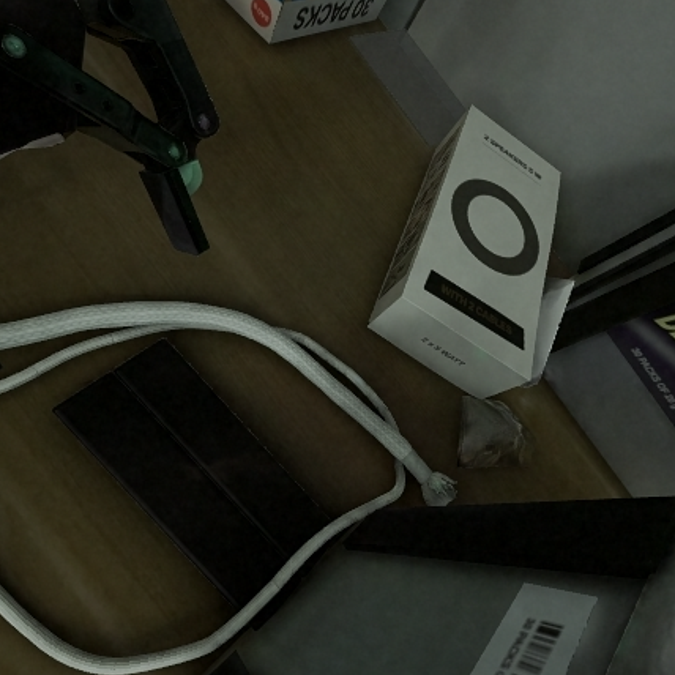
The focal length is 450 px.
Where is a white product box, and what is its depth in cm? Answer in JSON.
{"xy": [473, 232], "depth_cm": 34.0}
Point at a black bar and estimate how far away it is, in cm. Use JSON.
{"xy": [204, 458], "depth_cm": 24.1}
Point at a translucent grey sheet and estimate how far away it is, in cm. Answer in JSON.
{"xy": [407, 82], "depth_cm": 46.8}
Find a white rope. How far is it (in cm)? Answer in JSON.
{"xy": [434, 483], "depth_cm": 28.3}
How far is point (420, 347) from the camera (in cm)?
32.9
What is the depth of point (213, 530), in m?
0.231
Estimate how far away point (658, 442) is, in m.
0.355
